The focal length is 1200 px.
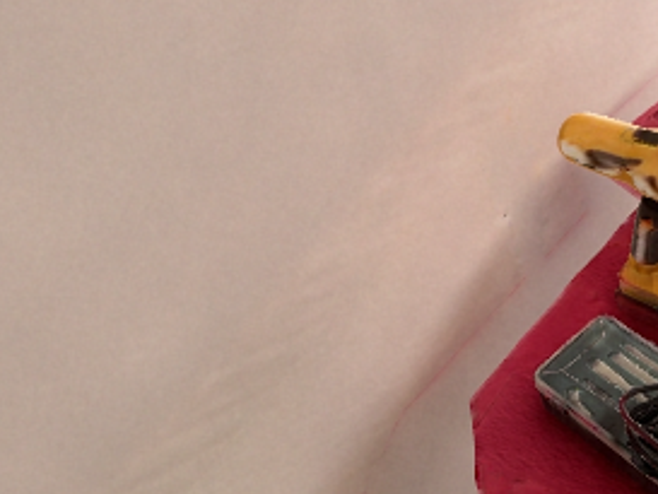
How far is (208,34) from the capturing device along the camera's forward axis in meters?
0.83

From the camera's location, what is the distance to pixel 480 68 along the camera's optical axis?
3.449ft

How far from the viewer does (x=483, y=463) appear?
101.1cm

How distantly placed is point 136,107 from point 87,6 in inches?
3.22

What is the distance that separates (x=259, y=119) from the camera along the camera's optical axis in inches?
35.12

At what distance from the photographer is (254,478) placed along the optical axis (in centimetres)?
104.5

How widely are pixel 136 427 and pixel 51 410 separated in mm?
82

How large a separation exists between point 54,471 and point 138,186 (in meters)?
0.21

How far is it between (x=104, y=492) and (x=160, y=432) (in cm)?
5.9

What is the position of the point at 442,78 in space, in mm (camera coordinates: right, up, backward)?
(97, 144, -1020)

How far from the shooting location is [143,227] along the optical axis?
2.809ft

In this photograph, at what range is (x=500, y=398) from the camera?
1051 mm

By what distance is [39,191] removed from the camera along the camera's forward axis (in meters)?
0.79

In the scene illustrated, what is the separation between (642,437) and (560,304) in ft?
0.71

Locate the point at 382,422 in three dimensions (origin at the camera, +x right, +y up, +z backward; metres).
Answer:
(0.051, -0.166, -1.147)

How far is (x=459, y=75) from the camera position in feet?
3.39

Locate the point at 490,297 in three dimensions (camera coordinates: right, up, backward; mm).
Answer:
(162, -51, -1198)
